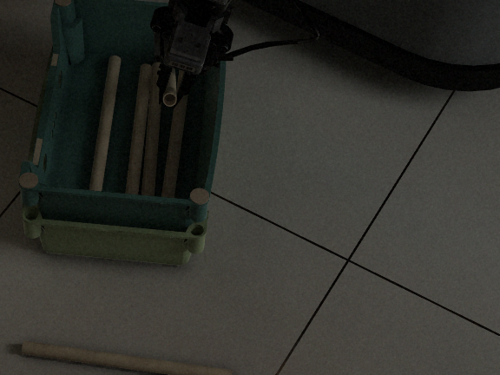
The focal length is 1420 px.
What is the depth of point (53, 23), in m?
1.795
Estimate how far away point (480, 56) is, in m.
1.826
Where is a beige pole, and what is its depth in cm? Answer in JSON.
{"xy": [136, 148], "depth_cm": 176.8}
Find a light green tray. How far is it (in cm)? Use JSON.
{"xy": [112, 236], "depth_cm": 170.9}
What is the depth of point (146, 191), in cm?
172.9
